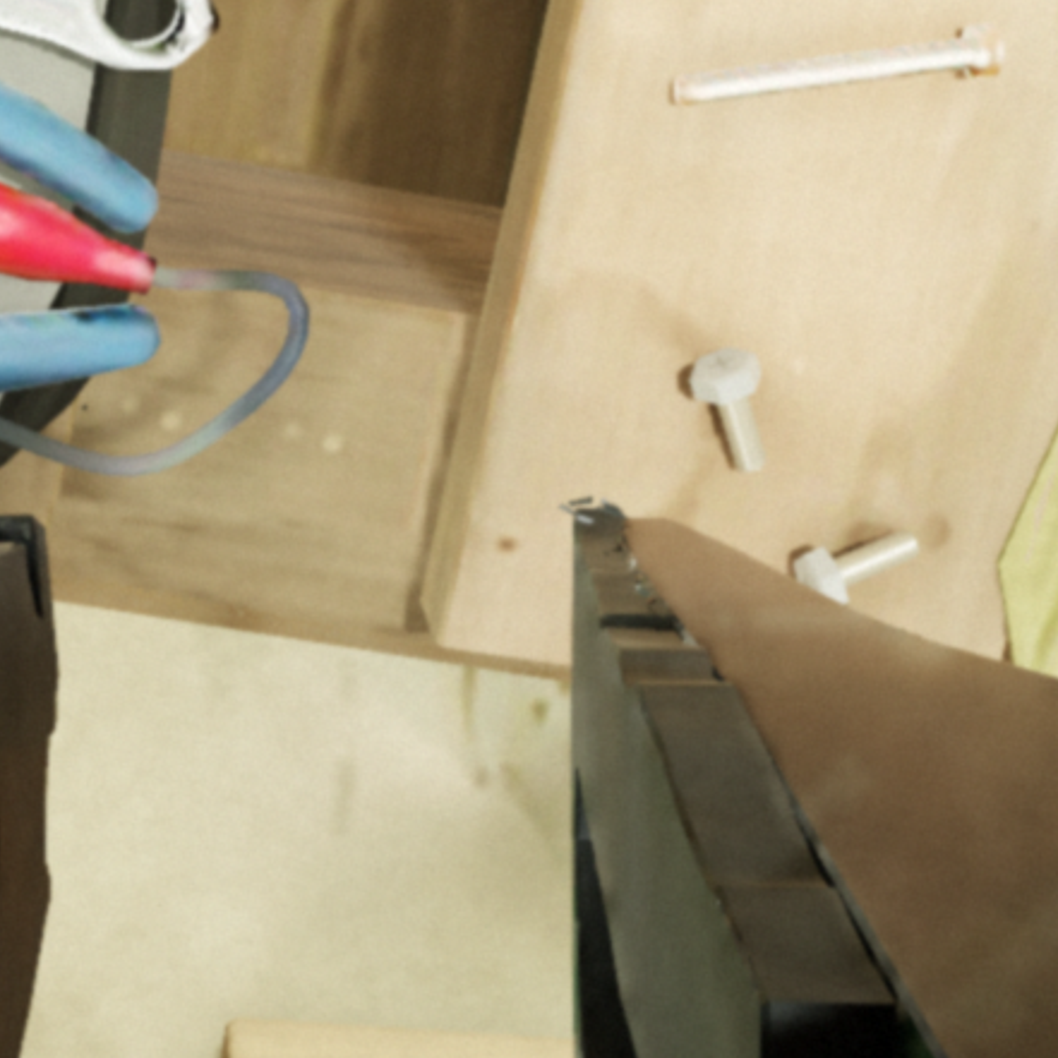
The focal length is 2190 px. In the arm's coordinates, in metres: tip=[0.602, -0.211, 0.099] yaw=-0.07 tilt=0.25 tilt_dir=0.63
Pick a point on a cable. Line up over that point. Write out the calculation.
Cable: pixel (10, 236)
Going straight down, the gripper lands at: (167, 54)
Error right in the image ≈ -0.022 m
Error up in the image ≈ -0.022 m
Image right, in the arm's axes = (cos(yaw), sin(yaw)) = (cos(-0.07), sin(-0.07)) = (0.998, -0.070)
Image up, in the arm's axes = (-sin(yaw), cos(yaw)) = (0.070, 0.998)
Move = error right × image right + error up × image up = -0.022 × (0.998, -0.070) + (-0.022) × (0.070, 0.998) = (-0.023, -0.020) m
New position = tip + move = (0.602, -0.211) + (-0.023, -0.020) = (0.579, -0.231) m
Length of the move = √((-0.023)² + (-0.020)²) = 0.030 m
Lined up before moving (within 0.02 m)? 0.030 ≥ 0.02, so no
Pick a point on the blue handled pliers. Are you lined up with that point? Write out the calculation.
Blue handled pliers: pixel (92, 176)
Going straight down, the gripper lands at: (167, 54)
Error right in the image ≈ -0.011 m
Error up in the image ≈ -0.015 m
Image right, in the arm's axes = (cos(yaw), sin(yaw)) = (cos(-0.07), sin(-0.07)) = (0.998, -0.070)
Image up, in the arm's axes = (-sin(yaw), cos(yaw)) = (0.070, 0.998)
Move = error right × image right + error up × image up = -0.011 × (0.998, -0.070) + (-0.015) × (0.070, 0.998) = (-0.012, -0.014) m
New position = tip + move = (0.602, -0.211) + (-0.012, -0.014) = (0.590, -0.225) m
Length of the move = √((-0.012)² + (-0.014)²) = 0.018 m
Lined up (within 0.02 m)? 0.018 < 0.02, so yes
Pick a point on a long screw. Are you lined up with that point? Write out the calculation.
Long screw: pixel (732, 85)
Going straight down, the gripper lands at: (167, 54)
Error right in the image ≈ 0.082 m
Error up in the image ≈ -0.010 m
Image right, in the arm's axes = (cos(yaw), sin(yaw)) = (cos(-0.07), sin(-0.07)) = (0.998, -0.070)
Image up, in the arm's axes = (-sin(yaw), cos(yaw)) = (0.070, 0.998)
Move = error right × image right + error up × image up = 0.082 × (0.998, -0.070) + (-0.010) × (0.070, 0.998) = (0.081, -0.016) m
New position = tip + move = (0.602, -0.211) + (0.081, -0.016) = (0.683, -0.227) m
Length of the move = √(0.081² + (-0.016)²) = 0.083 m
Lined up (within 0.02 m)? 0.083 ≥ 0.02, so no
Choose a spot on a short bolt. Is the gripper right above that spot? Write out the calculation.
Short bolt: pixel (732, 373)
Going straight down, the gripper lands at: (167, 54)
Error right in the image ≈ 0.082 m
Error up in the image ≈ -0.052 m
Image right, in the arm's axes = (cos(yaw), sin(yaw)) = (cos(-0.07), sin(-0.07)) = (0.998, -0.070)
Image up, in the arm's axes = (-sin(yaw), cos(yaw)) = (0.070, 0.998)
Move = error right × image right + error up × image up = 0.082 × (0.998, -0.070) + (-0.052) × (0.070, 0.998) = (0.078, -0.058) m
New position = tip + move = (0.602, -0.211) + (0.078, -0.058) = (0.680, -0.269) m
Length of the move = √(0.078² + (-0.058)²) = 0.097 m
Lined up (within 0.02 m)? 0.097 ≥ 0.02, so no
